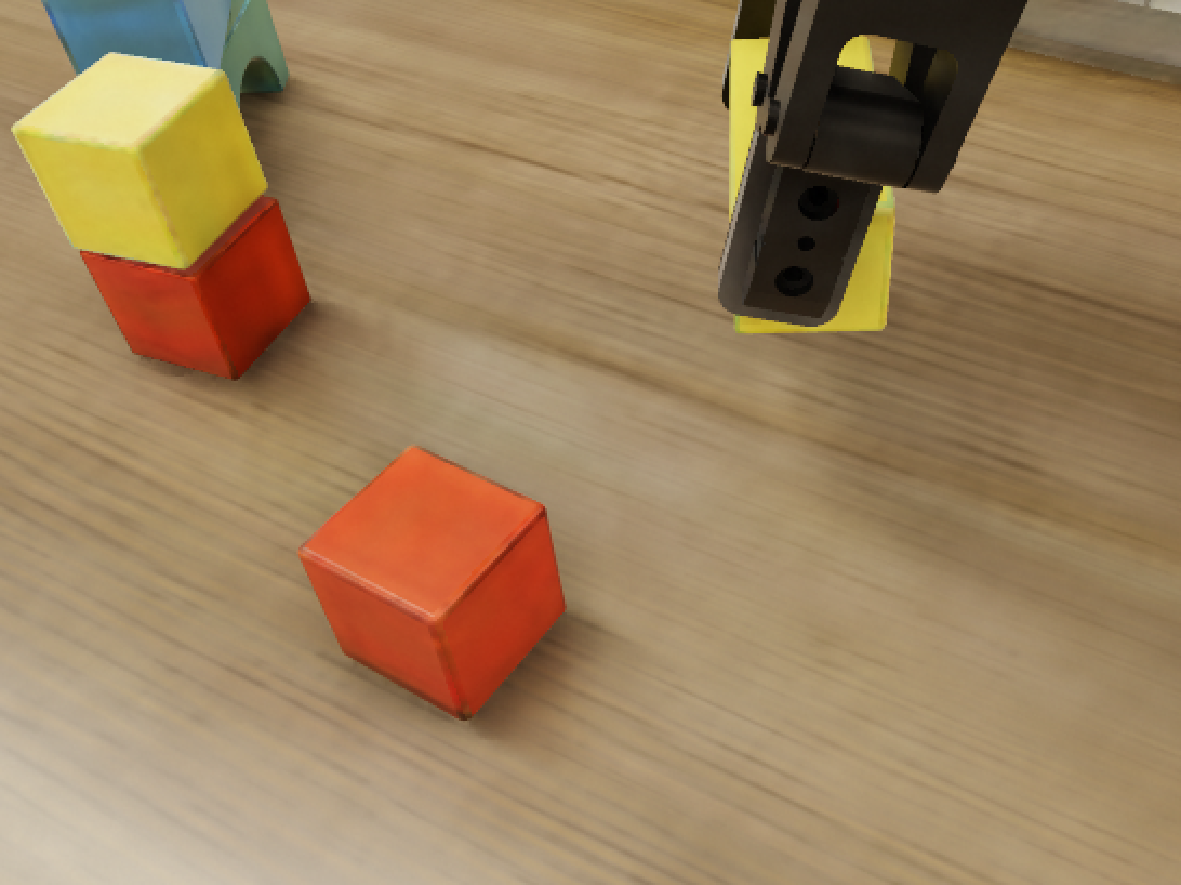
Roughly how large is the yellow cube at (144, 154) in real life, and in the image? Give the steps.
Actual size ~ 4.4 cm
Edge pixels: (97, 62), (198, 257)
Size in the image = sqrt((198 - 97)**2 + (257 - 62)**2) = 220 px
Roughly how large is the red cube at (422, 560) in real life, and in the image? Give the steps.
Actual size ~ 4.1 cm
Edge pixels: (352, 500), (527, 651)
Size in the image = sqrt((527 - 352)**2 + (651 - 500)**2) = 231 px
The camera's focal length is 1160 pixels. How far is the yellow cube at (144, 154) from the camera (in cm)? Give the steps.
Distance = focal length * actual size / size in the image = 1160 * 4.4 / 220 = 23.2 cm
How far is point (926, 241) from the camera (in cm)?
29.4
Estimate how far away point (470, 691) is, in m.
0.198
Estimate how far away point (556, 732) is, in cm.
20.1
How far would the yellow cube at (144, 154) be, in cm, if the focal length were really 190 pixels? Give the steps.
Distance = focal length * actual size / size in the image = 190 * 4.4 / 220 = 3.8 cm
